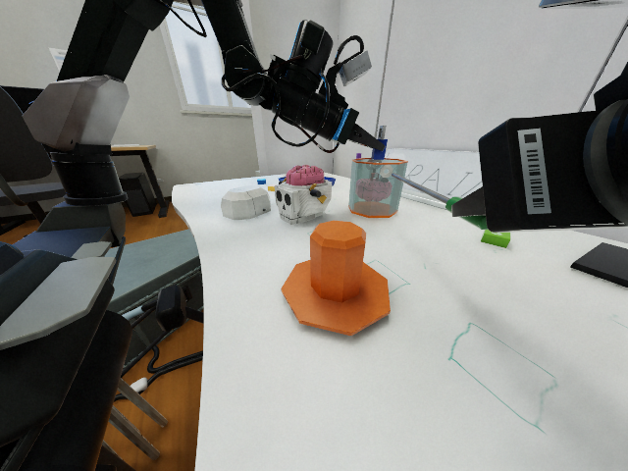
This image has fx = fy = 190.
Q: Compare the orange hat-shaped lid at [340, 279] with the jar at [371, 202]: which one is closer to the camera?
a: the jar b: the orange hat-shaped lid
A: b
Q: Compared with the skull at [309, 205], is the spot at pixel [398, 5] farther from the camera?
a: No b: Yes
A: b
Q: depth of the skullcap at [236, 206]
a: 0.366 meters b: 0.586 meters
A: a
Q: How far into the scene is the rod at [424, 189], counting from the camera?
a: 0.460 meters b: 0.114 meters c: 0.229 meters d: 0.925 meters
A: c
